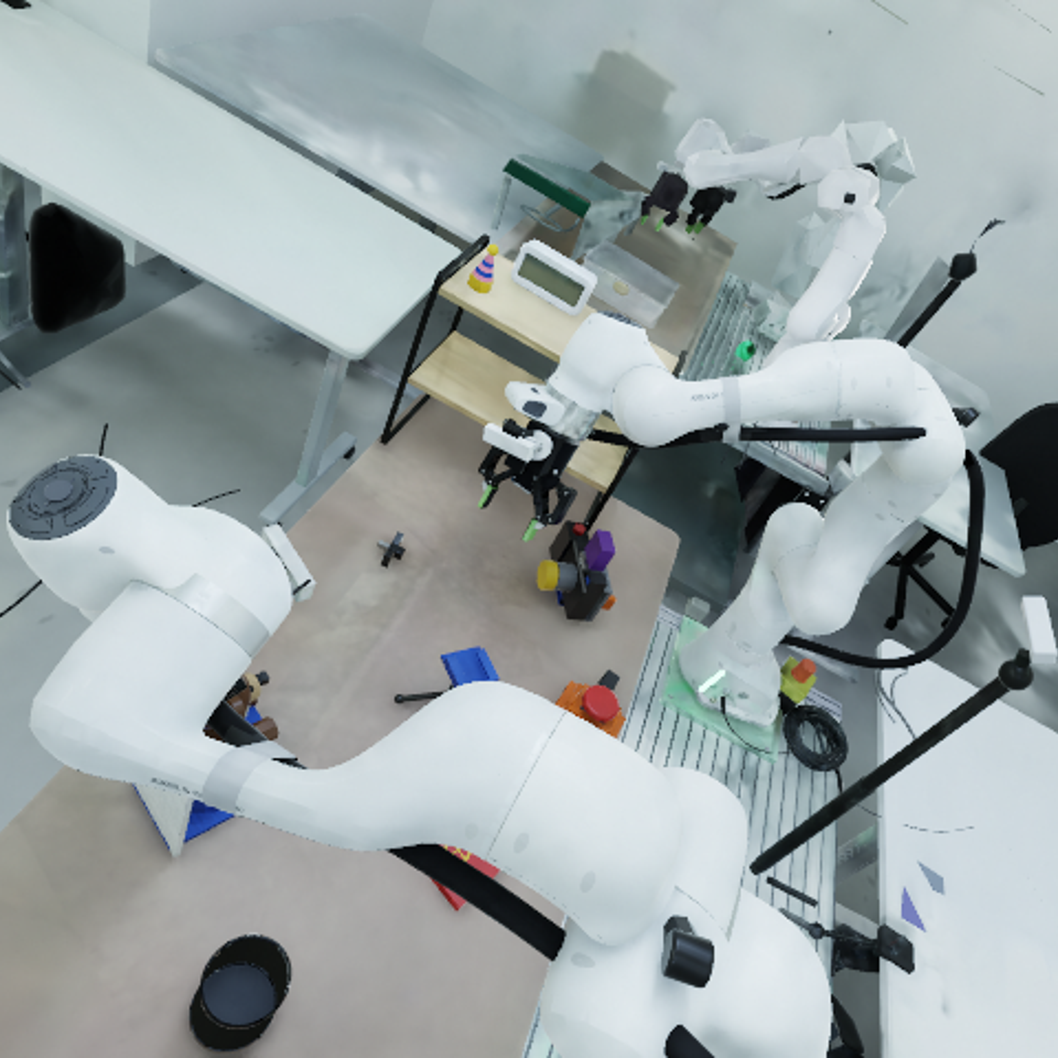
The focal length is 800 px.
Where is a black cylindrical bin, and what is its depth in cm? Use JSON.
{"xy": [219, 1003], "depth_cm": 80.4}
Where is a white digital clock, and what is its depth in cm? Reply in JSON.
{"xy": [543, 276], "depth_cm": 132.8}
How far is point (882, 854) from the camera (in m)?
1.405
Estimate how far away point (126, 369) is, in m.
2.445
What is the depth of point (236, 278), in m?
1.614
